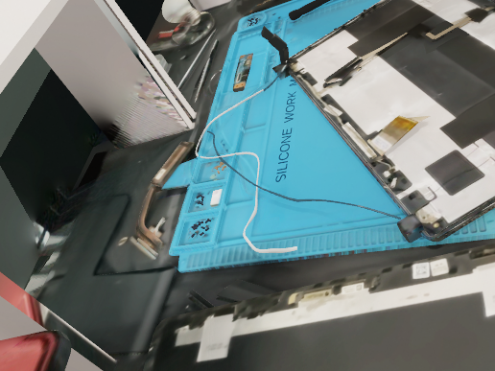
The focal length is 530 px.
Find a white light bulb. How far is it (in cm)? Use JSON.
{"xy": [172, 9], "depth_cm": 88.3}
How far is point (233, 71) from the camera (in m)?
0.735
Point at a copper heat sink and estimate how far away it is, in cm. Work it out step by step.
Position in the image: (179, 150)
Opposite edges: (157, 185), (190, 142)
Size in pixels = √((190 - 157)² + (185 - 142)²) = 54 px
Actual size ≈ 6.8 cm
Distance from the camera = focal length · actual size / size in pixels = 530 · 6.8 / 54 = 66.7 cm
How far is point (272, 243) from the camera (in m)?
0.483
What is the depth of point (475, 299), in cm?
30.0
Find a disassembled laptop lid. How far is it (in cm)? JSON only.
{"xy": [468, 61], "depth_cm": 53.3}
